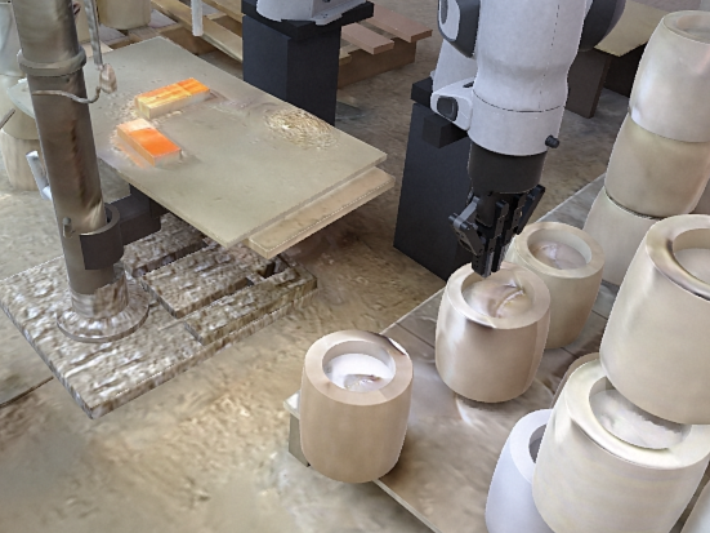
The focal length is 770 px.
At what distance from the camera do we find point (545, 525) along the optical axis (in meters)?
0.80

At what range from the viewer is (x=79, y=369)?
1.14 meters

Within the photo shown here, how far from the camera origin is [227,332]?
4.003 feet

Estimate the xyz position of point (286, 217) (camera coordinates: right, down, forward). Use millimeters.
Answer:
(-92, -65, 1034)

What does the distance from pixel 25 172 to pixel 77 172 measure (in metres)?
0.57

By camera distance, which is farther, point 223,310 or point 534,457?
point 223,310

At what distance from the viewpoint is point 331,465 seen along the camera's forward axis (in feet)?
2.95

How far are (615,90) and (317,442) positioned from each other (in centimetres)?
154.8

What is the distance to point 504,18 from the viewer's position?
0.68 metres

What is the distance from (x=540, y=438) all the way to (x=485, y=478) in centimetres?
12.0

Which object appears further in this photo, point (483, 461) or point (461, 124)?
point (483, 461)

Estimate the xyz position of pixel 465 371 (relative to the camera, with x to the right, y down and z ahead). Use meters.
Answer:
(0.137, 0.130, 0.974)

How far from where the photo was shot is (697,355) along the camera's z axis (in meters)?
0.63

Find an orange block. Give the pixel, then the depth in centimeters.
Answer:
[137,129], 113.1 centimeters

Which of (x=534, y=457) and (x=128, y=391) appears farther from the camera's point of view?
(x=128, y=391)

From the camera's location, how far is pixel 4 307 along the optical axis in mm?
1246

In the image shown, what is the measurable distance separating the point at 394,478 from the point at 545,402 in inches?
9.80

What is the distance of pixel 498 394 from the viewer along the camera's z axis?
99.0cm
